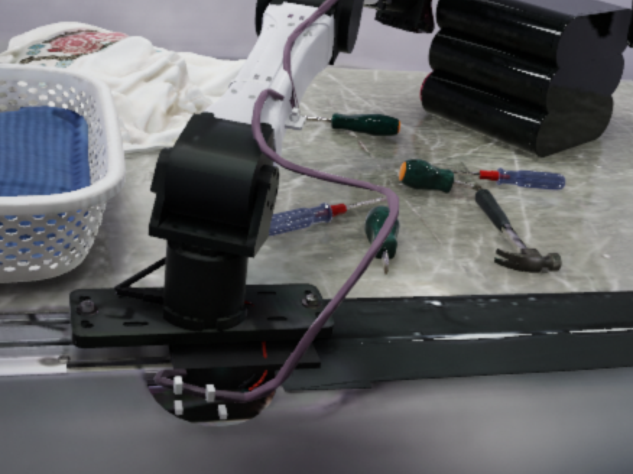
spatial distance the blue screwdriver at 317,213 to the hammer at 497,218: 7.7 inches.
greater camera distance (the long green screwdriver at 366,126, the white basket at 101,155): The long green screwdriver.
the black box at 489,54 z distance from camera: 49.2 inches.
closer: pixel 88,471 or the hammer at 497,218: Pixel 88,471.
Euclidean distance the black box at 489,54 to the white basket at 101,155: 21.9 inches.
